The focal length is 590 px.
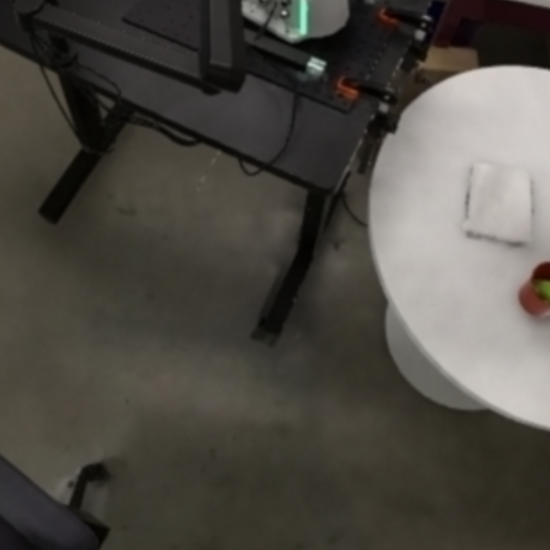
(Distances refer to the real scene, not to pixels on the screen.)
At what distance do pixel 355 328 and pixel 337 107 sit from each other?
0.994 metres

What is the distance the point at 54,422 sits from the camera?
5.506ft

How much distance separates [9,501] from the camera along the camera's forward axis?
0.917 meters

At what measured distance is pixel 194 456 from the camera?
1.669 metres

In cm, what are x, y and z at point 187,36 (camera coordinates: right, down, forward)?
(-17.0, -41.3, 100.0)

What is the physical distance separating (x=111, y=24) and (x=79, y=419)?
1.136 meters

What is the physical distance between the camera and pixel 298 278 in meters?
1.783

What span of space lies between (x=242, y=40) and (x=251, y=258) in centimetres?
143.1

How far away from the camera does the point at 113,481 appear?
1.627 meters

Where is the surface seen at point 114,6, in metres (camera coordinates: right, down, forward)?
(-0.328, -0.486, 1.033)

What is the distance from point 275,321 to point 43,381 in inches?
28.95

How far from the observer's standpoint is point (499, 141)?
4.039 ft

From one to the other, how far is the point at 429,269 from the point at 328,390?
758mm

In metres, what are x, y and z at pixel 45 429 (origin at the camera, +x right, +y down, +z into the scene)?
(-0.692, 0.472, 1.668)

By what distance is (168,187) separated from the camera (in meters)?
1.990

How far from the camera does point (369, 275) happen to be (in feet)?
6.257

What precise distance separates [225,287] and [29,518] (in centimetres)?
107.1

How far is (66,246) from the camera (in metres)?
1.888
